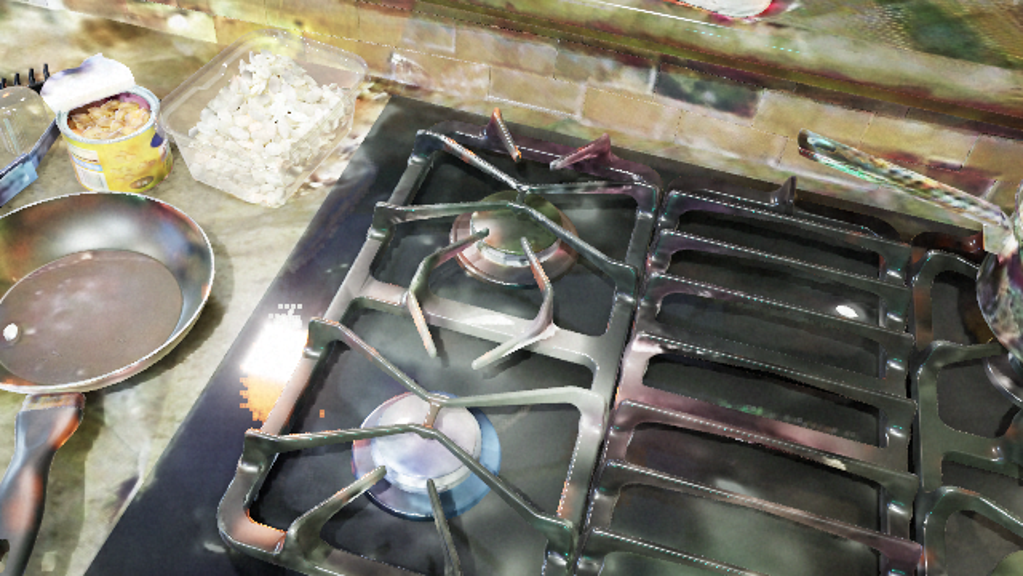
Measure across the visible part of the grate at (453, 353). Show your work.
Physical size ≈ 22.3 cm
Endpoints: (311, 318), (612, 392)
Size in pixels = √((612 - 311)² + (392 - 318)²) = 310 px
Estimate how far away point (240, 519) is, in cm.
57.7
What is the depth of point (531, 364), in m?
0.712
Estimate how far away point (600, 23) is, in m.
0.786
